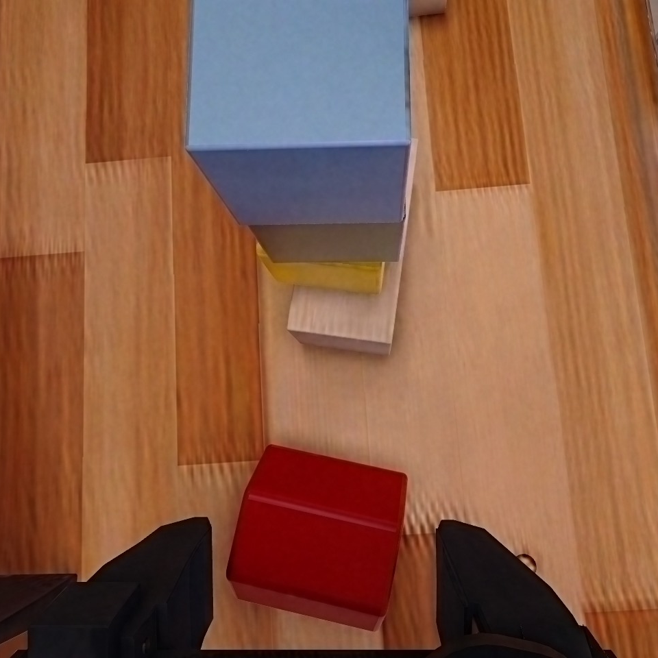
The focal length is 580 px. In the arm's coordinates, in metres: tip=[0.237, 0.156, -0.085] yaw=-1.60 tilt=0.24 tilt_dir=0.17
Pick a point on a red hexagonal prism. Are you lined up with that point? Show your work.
Red hexagonal prism: pixel (284, 561)
Going straight down, the gripper lands at: (325, 560)
Gap right in the image ≈ -0.010 m
Gap up in the image ≈ 0.000 m
Image right, in the arm's axes = (cos(yaw), sin(yaw)) = (cos(-1.60), sin(-1.60)) = (-0.029, -1.000)
Image up, in the arm's axes = (-sin(yaw), cos(yaw)) = (1.000, -0.029)
Move = gap right × image right + gap up × image up = -0.010 × (-0.029, -1.000) + 0.000 × (1.000, -0.029) = (0.000, 0.010) m
Target = tip + move = (0.237, 0.156) + (0.000, 0.010) = (0.237, 0.166) m
Length of the move = √(0.000² + 0.010²) = 0.010 m
Lined up (within 0.02 m)? 0.010 < 0.02, so yes
